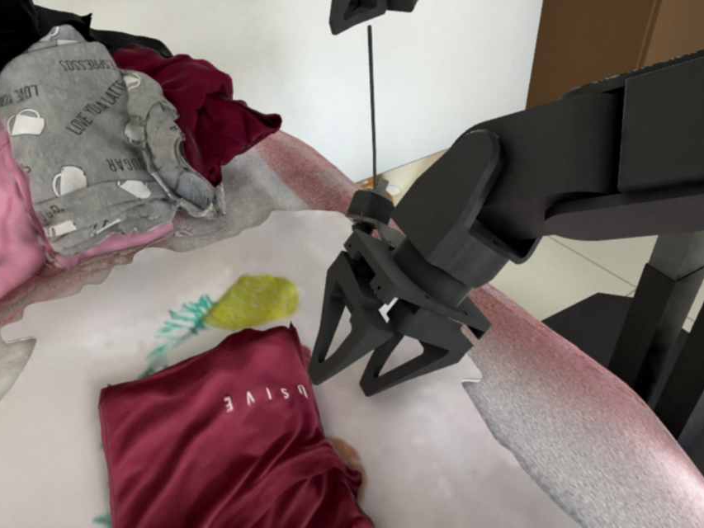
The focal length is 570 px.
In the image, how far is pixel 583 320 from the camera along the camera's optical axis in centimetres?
122.0

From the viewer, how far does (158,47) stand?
72.7 centimetres

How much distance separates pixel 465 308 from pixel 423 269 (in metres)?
0.05

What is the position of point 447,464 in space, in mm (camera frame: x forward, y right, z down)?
(402, 67, 142)

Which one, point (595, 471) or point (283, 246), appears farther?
point (283, 246)

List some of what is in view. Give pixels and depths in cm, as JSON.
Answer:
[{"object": "grey garment", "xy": [110, 162], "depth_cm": 56.6}]

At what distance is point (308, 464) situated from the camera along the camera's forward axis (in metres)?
0.39

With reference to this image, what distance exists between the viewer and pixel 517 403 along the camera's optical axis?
454mm

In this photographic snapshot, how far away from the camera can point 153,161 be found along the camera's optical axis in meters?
0.58

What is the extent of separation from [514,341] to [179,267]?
336 mm

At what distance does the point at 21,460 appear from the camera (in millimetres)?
428

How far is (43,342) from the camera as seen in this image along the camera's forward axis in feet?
1.66

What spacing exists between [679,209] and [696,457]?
2.898ft

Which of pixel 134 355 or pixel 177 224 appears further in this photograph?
pixel 177 224

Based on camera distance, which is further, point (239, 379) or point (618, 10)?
point (618, 10)

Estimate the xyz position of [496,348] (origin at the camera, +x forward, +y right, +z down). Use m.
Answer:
(0.501, 0.127, 0.075)

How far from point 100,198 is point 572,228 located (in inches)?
17.10

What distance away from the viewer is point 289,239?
2.031 feet
